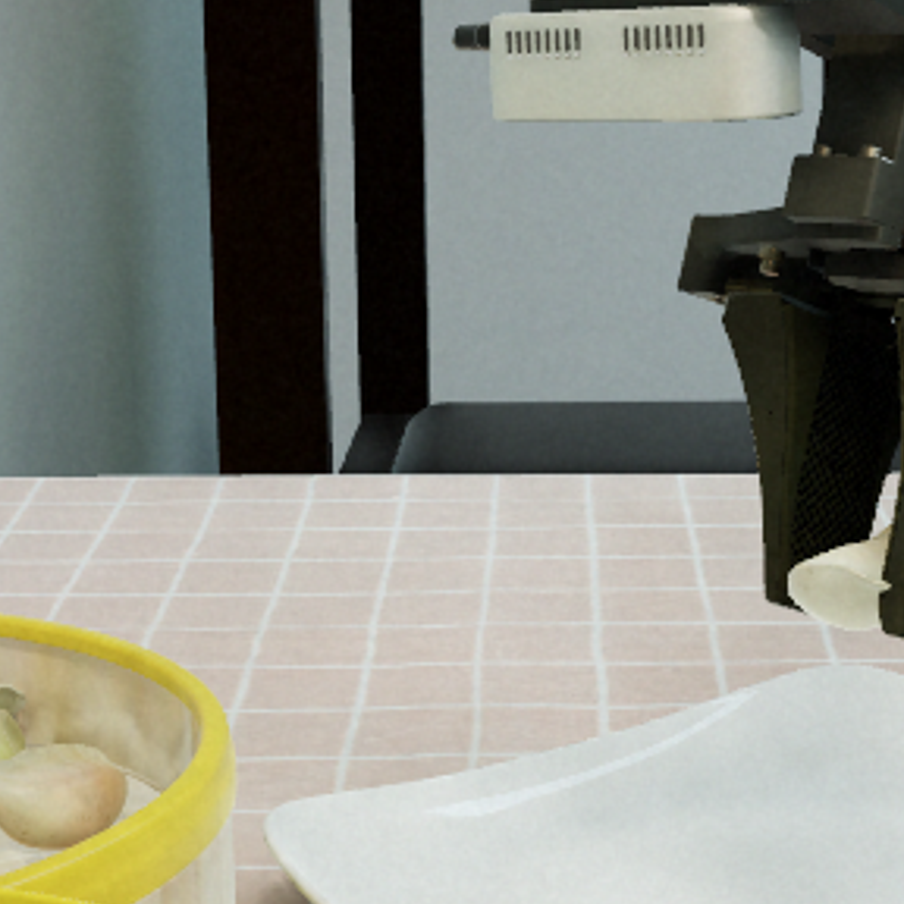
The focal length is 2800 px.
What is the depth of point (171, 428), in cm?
235.2
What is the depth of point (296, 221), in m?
1.887
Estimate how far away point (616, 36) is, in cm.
59.9
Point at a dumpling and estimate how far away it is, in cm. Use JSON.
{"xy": [827, 597], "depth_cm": 61.4}
